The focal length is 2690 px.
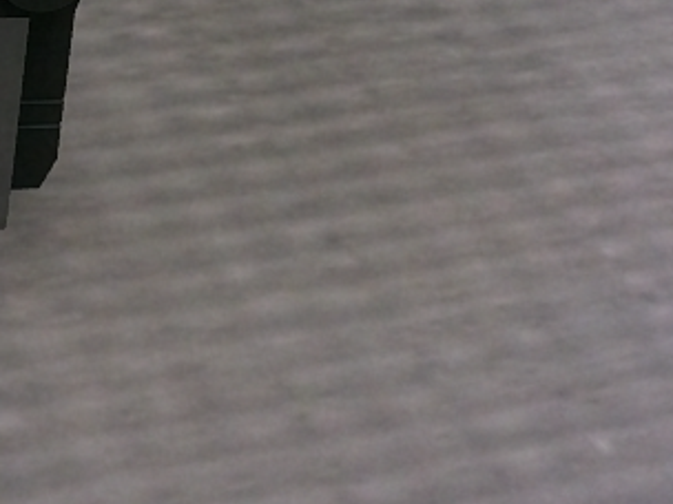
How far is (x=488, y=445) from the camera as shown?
377mm

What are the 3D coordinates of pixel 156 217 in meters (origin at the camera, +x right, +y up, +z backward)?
(-0.027, 0.005, -0.408)

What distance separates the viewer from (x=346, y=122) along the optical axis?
0.436 metres

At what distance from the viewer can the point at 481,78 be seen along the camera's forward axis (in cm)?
45.2

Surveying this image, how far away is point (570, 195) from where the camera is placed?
429mm

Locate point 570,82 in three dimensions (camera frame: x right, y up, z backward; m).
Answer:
(0.040, 0.029, -0.455)

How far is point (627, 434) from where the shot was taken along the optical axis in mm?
384

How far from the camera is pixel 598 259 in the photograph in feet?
1.365

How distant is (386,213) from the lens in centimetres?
41.7

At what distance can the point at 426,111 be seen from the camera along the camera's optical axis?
442mm

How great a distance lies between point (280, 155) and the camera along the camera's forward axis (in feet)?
1.396
